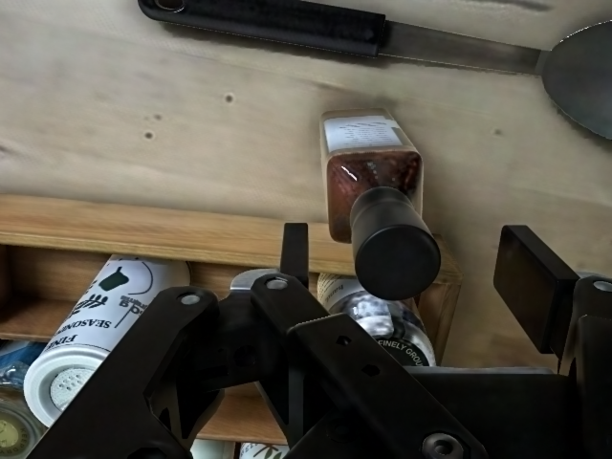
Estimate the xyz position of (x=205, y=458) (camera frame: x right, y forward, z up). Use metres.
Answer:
(-0.063, 0.331, -0.143)

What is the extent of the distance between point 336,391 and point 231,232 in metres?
0.216

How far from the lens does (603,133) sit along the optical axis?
0.927ft

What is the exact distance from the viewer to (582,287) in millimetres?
119

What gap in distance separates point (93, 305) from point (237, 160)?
113 mm

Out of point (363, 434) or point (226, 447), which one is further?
point (226, 447)

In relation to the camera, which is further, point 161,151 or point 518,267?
point 161,151

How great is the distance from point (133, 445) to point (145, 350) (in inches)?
0.89

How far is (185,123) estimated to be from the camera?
296 millimetres

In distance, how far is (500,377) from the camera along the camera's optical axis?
0.309 ft

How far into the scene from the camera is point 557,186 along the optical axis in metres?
0.313

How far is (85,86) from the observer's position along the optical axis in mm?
287

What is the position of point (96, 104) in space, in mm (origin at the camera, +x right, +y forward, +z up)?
(-115, 291, 69)

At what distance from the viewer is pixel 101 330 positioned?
22.8 cm

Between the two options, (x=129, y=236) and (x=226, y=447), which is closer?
(x=129, y=236)

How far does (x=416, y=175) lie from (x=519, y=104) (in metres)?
0.125

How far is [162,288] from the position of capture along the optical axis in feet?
0.910

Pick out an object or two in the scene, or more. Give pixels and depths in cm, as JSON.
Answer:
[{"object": "brown bottle", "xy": [374, 151], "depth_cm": 21.1}, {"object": "black handled spoon", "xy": [567, 79], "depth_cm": 28.5}]
